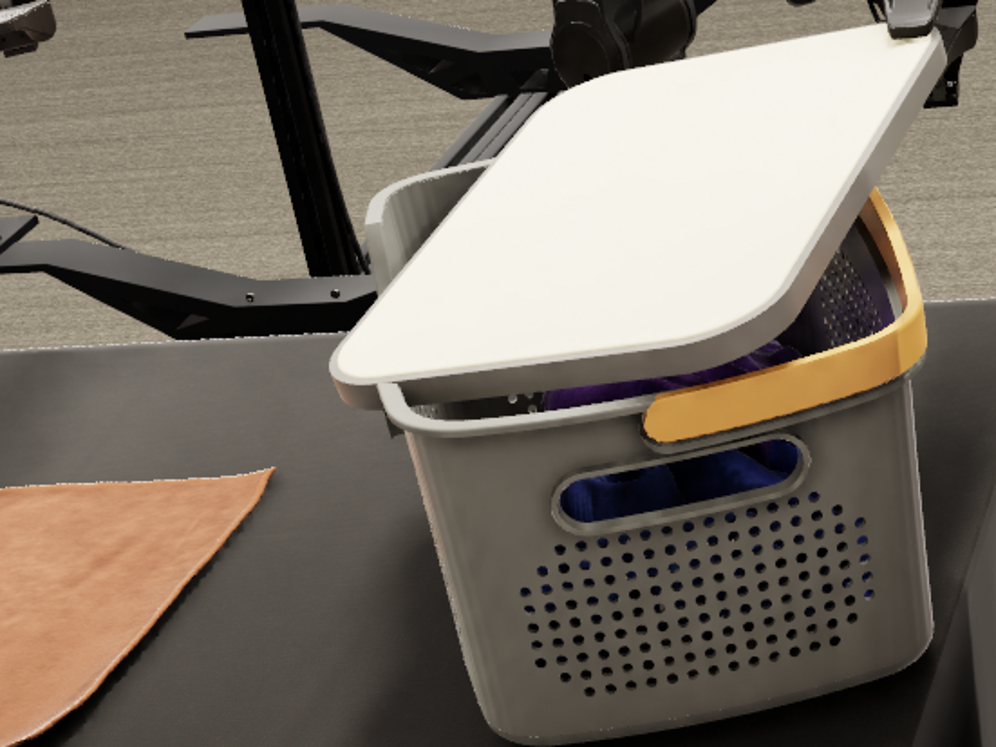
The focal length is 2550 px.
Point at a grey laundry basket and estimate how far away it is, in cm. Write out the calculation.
Position in the image: (498, 483)
Opposite edges: (442, 575), (914, 420)
Size in the image = sqrt((914 - 442)^2 + (575 - 420)^2) = 497 px
Real size ≈ 23.7 cm
Distance = focal length * real size / size in the image = 2550 * 23.7 / 497 = 121.6 cm
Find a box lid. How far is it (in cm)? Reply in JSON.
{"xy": [602, 270], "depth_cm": 123.9}
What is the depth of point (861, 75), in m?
1.34
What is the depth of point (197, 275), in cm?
199.3
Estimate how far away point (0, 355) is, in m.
1.89
